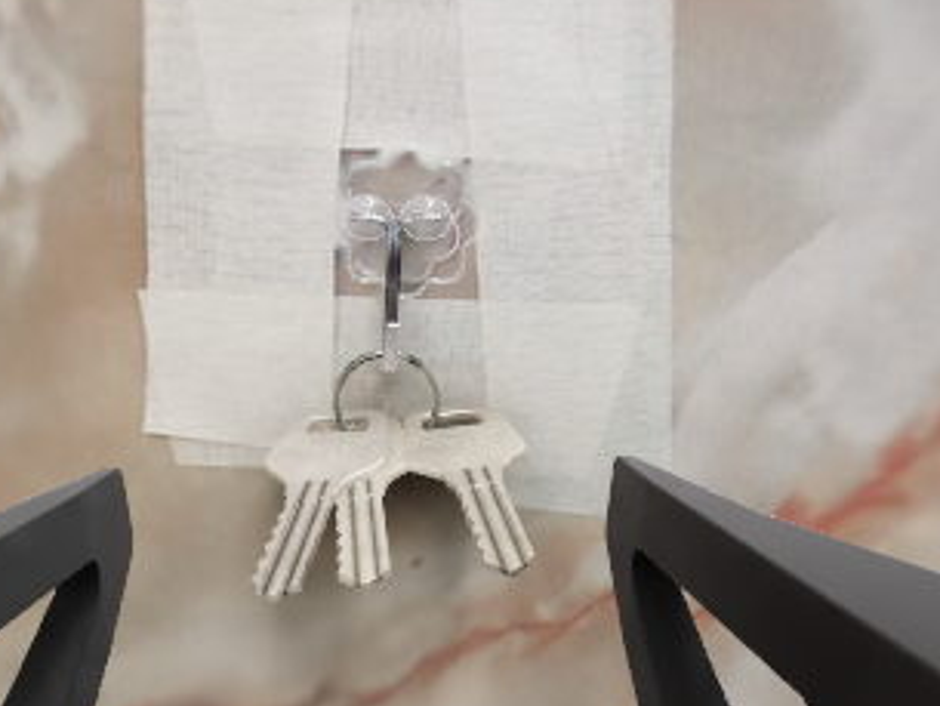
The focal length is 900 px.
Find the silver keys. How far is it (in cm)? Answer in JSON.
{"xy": [374, 442], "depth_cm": 15.9}
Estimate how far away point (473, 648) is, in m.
0.192
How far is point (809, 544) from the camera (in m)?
0.083
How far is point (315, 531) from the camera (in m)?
0.139
